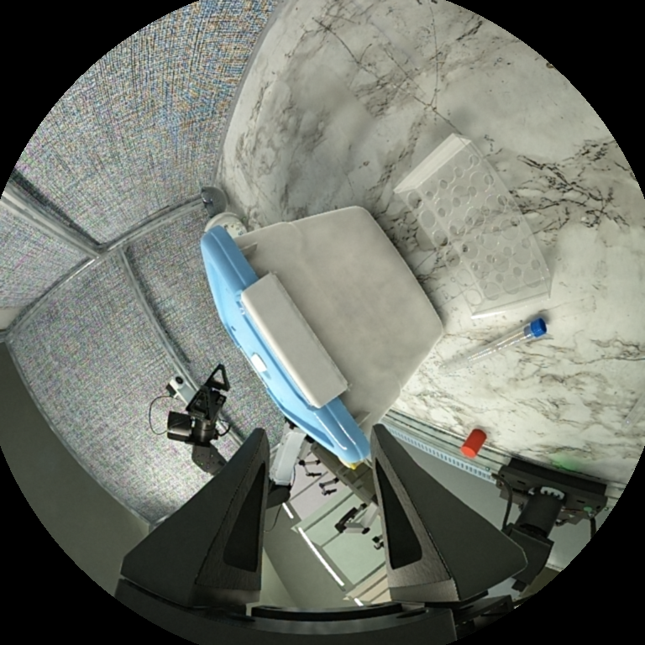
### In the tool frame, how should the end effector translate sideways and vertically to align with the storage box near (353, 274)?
The alignment correction needed for the storage box near (353, 274) in the gripper's frame is 0.033 m to the right and 0.030 m up.

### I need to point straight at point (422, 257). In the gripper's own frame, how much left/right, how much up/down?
The sideways and vertical offset from the gripper's axis to point (422, 257) is 0.111 m to the right and 0.044 m up.

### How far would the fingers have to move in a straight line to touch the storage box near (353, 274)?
About 0.153 m from the storage box near (353, 274).

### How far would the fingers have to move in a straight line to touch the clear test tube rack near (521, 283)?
About 0.168 m from the clear test tube rack near (521, 283).

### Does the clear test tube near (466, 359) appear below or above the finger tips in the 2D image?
The clear test tube near (466, 359) appears above the finger tips in the 2D image.

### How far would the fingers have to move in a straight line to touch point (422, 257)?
About 0.212 m from point (422, 257).

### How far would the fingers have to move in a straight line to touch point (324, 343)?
About 0.094 m from point (324, 343).

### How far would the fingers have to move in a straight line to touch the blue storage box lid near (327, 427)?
About 0.071 m from the blue storage box lid near (327, 427).

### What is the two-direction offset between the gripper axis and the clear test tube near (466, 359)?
To center the clear test tube near (466, 359) on the tool axis, the gripper moves 0.167 m to the right and 0.056 m down.

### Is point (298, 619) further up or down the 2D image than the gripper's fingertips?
In the 2D image, point (298, 619) appears further down.

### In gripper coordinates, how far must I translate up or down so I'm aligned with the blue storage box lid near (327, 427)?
In the gripper's frame, the vertical correction needed to align with the blue storage box lid near (327, 427) is 0.053 m down.

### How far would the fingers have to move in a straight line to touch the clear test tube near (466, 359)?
About 0.216 m from the clear test tube near (466, 359).

